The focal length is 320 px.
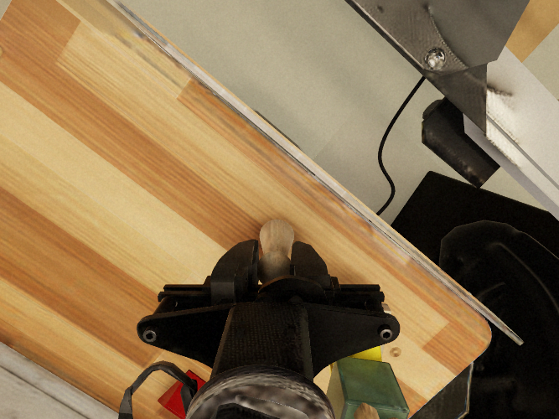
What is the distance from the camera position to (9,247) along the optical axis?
23.1cm

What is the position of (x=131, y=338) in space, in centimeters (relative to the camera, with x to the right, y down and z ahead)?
(-11.2, 9.7, 25.0)

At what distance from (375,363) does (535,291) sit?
0.886 feet

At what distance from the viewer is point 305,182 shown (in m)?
0.21

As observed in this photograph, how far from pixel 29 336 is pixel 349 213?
254 millimetres

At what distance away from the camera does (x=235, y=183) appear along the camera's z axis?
0.710 ft

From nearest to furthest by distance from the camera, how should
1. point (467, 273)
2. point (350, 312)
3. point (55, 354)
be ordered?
point (350, 312) < point (55, 354) < point (467, 273)

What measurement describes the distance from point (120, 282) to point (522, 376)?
0.38m

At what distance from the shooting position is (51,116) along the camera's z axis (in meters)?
0.21

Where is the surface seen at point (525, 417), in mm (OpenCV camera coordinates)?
(225, 190, 296)

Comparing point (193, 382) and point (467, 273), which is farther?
point (467, 273)

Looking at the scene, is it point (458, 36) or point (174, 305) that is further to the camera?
point (458, 36)

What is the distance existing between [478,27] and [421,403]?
0.27 meters

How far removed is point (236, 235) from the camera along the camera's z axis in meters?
0.23

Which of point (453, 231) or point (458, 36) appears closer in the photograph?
point (458, 36)

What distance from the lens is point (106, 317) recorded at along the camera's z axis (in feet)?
0.80

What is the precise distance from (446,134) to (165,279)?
0.23 m

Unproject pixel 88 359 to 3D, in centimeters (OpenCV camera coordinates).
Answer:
(-14.6, 11.5, 25.6)

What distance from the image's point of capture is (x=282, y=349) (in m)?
0.10

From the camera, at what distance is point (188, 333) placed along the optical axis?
0.419 feet

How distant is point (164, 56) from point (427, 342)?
272 millimetres

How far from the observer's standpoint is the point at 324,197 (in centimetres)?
21.8

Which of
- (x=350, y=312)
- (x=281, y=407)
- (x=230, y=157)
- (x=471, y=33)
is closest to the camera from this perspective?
(x=281, y=407)
